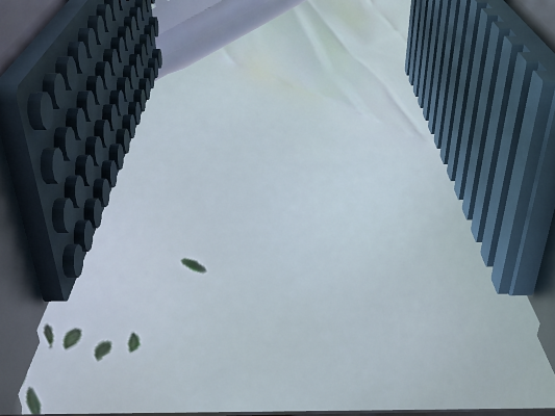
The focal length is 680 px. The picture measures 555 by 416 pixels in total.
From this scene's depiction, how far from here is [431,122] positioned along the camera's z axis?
0.094 metres

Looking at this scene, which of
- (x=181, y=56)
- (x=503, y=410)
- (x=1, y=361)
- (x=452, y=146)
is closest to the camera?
(x=503, y=410)

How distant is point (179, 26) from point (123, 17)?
128 mm

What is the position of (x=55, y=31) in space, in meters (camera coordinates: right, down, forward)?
(-0.021, -0.017, 0.064)

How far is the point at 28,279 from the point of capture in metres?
0.061

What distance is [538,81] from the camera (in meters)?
0.054

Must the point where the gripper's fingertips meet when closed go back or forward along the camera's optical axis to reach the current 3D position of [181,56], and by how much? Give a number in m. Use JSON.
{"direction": "forward", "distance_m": 0.108}

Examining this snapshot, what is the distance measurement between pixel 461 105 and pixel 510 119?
1.7 cm

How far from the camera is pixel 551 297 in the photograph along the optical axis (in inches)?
2.36

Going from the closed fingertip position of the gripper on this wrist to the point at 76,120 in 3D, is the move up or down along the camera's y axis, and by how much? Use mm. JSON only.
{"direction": "down", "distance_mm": 24}

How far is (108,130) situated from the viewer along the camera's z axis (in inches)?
3.05

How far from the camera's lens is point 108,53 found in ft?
0.260

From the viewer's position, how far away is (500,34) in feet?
0.212

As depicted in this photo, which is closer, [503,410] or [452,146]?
[503,410]

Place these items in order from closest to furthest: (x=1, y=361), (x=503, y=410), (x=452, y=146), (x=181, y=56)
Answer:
1. (x=503, y=410)
2. (x=1, y=361)
3. (x=452, y=146)
4. (x=181, y=56)

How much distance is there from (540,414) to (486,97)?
50mm

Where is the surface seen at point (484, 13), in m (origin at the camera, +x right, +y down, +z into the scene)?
(0.021, -0.020, 0.069)

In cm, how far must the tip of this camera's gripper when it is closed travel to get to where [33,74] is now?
5.9

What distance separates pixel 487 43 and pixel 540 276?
2.4 cm

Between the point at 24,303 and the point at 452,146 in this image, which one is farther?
the point at 452,146

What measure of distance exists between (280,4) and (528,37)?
177mm

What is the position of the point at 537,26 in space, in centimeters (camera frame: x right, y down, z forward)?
(2.4, -1.7, 6.3)

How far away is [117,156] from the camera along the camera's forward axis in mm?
81

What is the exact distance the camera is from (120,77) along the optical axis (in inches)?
3.41

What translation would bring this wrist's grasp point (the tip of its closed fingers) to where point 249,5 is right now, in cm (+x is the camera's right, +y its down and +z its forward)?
(-1.0, -3.4, 11.4)

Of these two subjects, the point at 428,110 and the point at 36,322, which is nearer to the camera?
the point at 36,322
